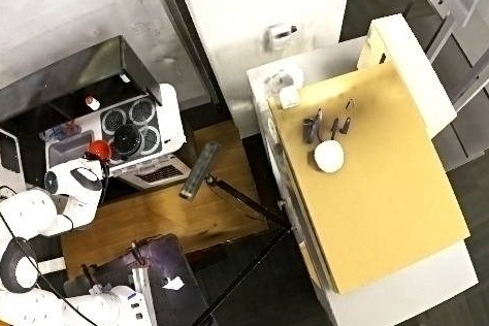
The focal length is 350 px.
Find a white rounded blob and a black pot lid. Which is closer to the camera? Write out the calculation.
White rounded blob: pixel (327, 157), depth ~ 73.3 cm
Black pot lid: pixel (121, 141), depth ~ 120.5 cm
Depths: 73.3 < 120.5
Answer: white rounded blob
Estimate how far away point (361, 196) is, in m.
0.75
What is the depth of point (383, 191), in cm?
75.0
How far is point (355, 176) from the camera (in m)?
0.76
